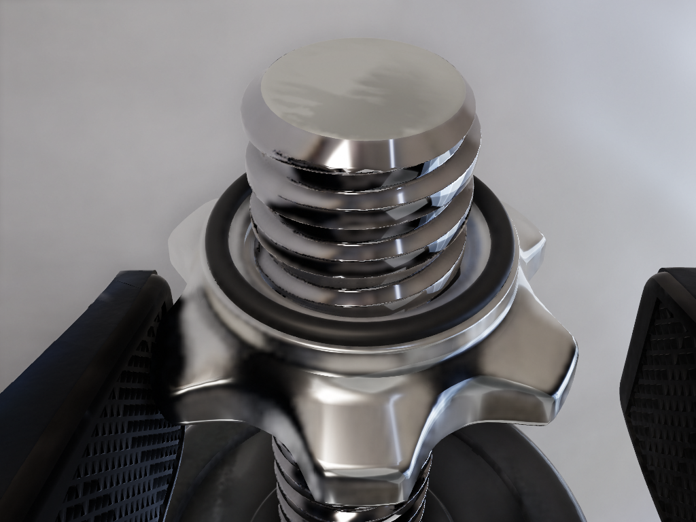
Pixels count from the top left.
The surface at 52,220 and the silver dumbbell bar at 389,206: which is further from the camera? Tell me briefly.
The surface at 52,220 is the more distant one.

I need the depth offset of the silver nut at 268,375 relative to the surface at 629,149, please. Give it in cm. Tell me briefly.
-10.4 cm, approximately.

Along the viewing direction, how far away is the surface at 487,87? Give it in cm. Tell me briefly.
14.8 cm from the camera.

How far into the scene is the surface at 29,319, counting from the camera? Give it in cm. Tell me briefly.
It's 13.1 cm away.

